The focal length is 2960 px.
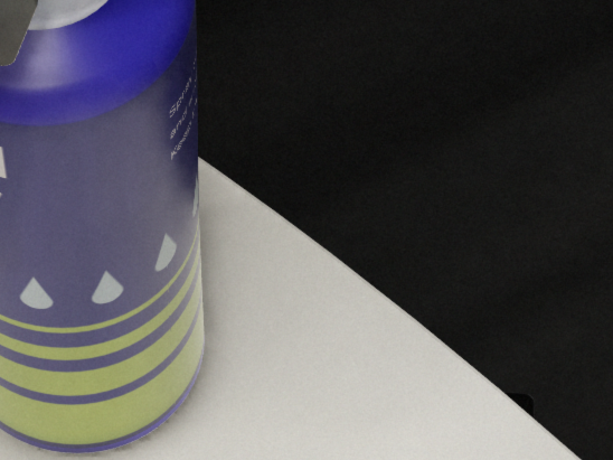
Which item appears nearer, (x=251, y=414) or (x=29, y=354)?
(x=29, y=354)

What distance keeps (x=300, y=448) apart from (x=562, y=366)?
2.700ft

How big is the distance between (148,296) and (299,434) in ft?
0.22

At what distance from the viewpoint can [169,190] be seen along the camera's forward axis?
0.53 metres

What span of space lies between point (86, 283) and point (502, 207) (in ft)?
3.06

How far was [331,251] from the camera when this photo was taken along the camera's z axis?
1445mm

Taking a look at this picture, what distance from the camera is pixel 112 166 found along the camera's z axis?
0.50m

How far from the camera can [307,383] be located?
0.61m

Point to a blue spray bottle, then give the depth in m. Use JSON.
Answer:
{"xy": [15, 225], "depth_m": 0.518}

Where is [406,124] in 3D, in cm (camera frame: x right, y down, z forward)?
(5.0, -5.3, 148.1)

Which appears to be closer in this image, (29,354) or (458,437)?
(29,354)

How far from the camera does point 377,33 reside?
1507 millimetres

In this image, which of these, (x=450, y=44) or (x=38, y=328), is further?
(x=450, y=44)

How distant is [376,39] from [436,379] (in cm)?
90.1

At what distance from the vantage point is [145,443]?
1.982ft

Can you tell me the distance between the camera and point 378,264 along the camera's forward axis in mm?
1442

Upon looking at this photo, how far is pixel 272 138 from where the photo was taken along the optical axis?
4.840 feet

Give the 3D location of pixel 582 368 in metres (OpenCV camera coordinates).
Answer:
(0.132, 0.066, 1.417)
